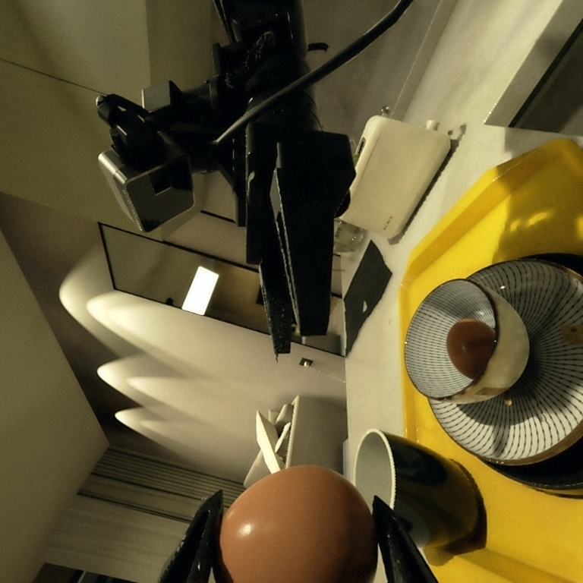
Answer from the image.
How distant is the striped bowl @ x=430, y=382 from the gripper fingertips? Tell me briefly.
204 mm away.
